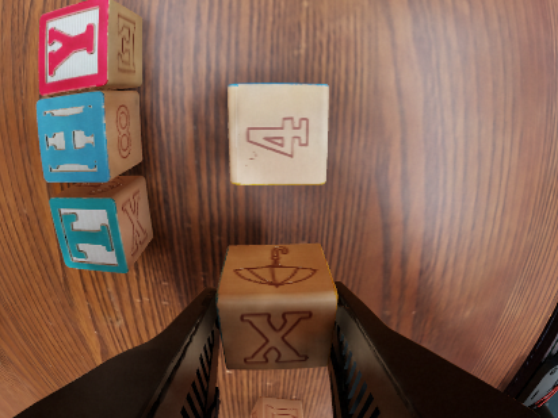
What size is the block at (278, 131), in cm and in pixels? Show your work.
Physical span: about 3.0 cm
Edge pixels: (278, 82), (278, 185)
Span in the image = 185 - 82 = 103 px
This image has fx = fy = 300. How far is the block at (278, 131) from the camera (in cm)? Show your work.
Depth = focal length * physical span / span in the image = 300 * 3.0 / 103 = 8.7 cm
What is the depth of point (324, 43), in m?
0.10
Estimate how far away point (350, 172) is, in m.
0.12
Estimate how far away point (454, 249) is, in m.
0.13
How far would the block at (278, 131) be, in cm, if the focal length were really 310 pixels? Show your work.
Depth = focal length * physical span / span in the image = 310 * 3.0 / 103 = 9.0 cm
